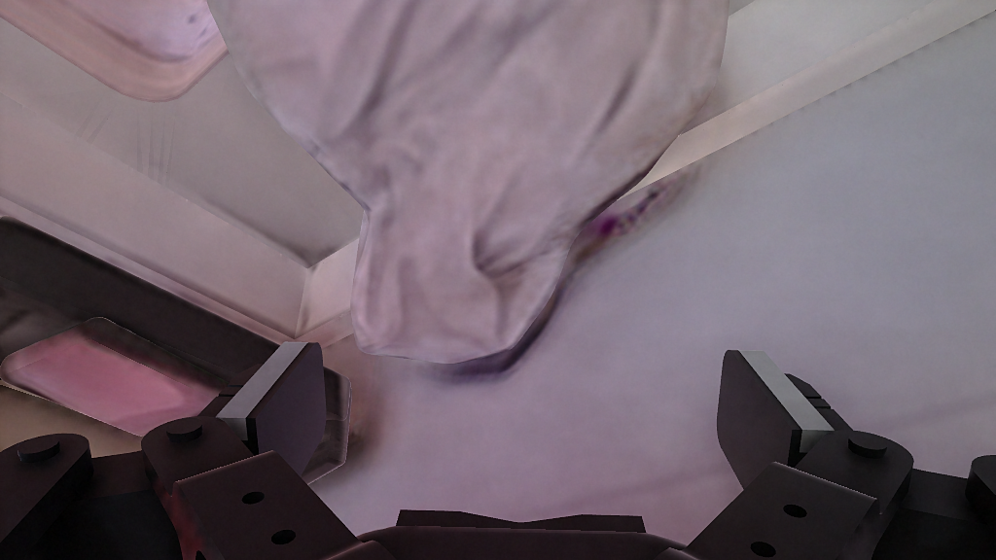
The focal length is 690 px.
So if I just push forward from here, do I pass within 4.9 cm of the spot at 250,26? No.
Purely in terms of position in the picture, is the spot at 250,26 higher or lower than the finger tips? Higher.
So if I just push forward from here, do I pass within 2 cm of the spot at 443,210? No.
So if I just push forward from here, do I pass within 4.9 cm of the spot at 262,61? No.
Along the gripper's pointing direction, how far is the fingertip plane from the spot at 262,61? 6.9 cm.
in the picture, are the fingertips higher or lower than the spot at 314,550 Higher.
